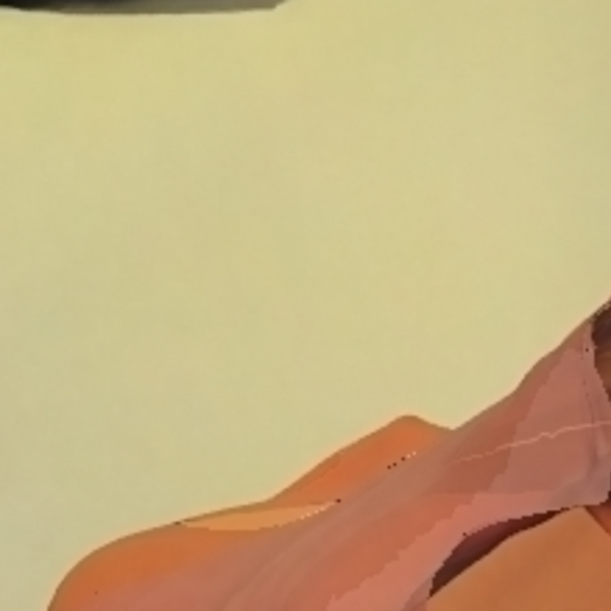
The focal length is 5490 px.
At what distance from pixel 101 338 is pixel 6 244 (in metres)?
0.029

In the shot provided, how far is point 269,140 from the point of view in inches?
44.31

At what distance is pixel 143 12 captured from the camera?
3.743 ft

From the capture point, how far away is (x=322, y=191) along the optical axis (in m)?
1.119

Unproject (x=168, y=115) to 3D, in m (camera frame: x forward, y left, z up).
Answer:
(1.128, 0.028, 0.039)

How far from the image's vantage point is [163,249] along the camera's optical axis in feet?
3.644

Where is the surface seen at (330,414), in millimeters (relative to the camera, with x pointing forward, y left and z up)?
(1092, -5, -22)

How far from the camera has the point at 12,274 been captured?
3.629ft

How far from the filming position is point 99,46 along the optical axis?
3.728 ft

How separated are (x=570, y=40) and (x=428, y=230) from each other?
0.184 ft

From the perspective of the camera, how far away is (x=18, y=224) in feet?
3.650

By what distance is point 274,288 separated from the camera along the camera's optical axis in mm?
1107

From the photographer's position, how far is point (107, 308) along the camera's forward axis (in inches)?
43.42

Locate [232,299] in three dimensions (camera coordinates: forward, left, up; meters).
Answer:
(1.105, 0.015, 0.001)

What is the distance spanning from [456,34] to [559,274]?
62 mm
